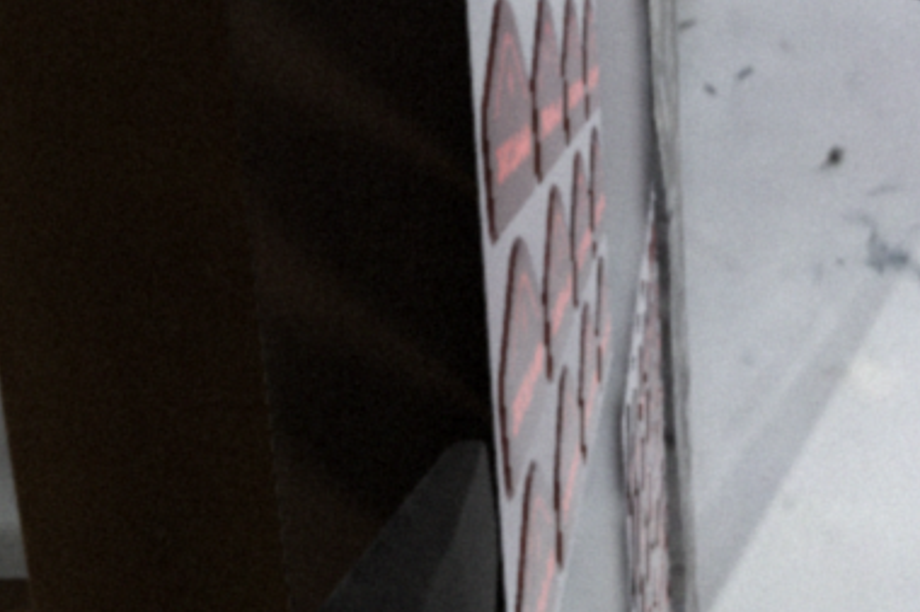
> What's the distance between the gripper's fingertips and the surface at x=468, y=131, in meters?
0.055 meters
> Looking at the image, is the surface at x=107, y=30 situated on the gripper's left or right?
left
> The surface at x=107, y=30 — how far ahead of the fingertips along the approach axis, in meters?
0.101 meters
